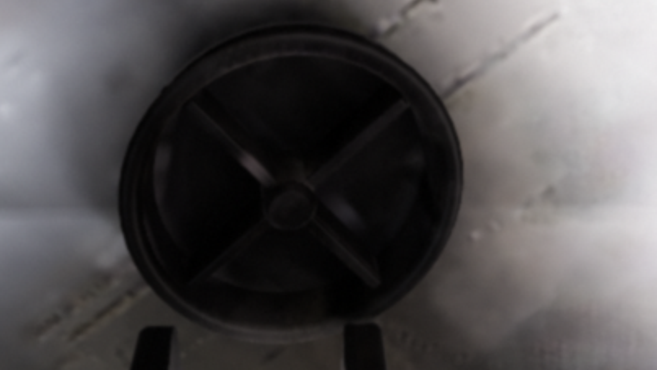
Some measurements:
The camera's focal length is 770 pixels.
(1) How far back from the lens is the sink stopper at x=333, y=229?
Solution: 20.0cm
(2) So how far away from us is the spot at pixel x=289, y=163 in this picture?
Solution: 19.3cm
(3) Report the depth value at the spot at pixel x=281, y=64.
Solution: 18.6cm
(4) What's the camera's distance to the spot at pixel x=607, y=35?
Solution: 20.3cm
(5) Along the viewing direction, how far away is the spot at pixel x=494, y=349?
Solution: 25.6cm
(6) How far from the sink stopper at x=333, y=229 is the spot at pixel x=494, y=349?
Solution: 8.9cm
